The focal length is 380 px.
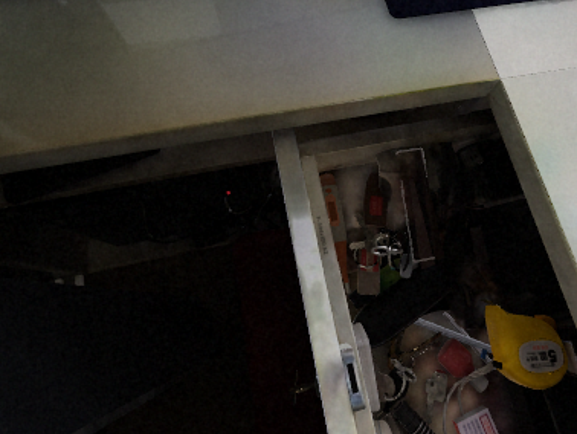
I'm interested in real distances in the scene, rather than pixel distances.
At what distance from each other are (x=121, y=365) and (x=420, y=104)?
0.428 m

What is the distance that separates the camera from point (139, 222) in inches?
31.76

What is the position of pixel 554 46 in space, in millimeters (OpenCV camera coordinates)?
(233, -148, 282)

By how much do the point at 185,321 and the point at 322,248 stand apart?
50.5cm

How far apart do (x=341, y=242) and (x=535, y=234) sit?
24.2cm

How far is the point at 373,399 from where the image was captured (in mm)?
382

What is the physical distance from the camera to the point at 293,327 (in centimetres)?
83.7

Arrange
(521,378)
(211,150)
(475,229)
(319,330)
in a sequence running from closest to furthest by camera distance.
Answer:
(319,330), (521,378), (475,229), (211,150)

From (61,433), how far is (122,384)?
120mm

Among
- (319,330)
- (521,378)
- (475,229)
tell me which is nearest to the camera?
(319,330)

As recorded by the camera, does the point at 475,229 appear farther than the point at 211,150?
No

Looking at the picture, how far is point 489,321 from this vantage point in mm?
373

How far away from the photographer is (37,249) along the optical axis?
33.10 inches

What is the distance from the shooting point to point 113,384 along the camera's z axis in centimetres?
44.9

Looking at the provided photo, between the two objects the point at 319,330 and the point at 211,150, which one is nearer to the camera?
the point at 319,330

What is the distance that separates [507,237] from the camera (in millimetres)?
426

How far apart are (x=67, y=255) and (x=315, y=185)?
2.478 ft

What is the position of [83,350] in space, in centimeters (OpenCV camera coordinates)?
(-19.2, 12.5, 43.0)

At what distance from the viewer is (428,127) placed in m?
0.387

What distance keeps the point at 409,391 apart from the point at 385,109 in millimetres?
303

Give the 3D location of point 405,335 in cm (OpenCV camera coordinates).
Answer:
(13.5, 13.0, 42.7)

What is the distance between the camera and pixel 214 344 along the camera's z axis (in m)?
0.897
